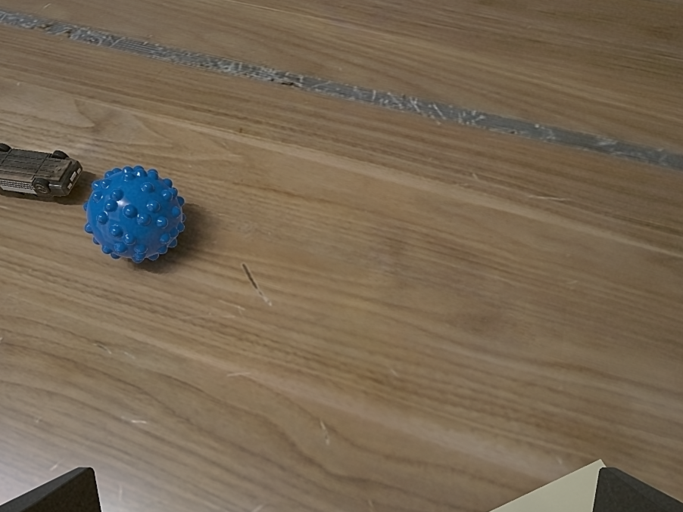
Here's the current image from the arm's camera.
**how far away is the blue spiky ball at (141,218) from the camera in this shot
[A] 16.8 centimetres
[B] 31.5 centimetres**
B

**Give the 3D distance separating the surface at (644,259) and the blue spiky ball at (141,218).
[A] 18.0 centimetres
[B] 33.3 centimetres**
B

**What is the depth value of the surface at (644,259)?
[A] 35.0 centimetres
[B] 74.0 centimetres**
A

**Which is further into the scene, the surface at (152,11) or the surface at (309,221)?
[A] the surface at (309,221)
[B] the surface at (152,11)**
B

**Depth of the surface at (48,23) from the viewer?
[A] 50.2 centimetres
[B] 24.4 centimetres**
A

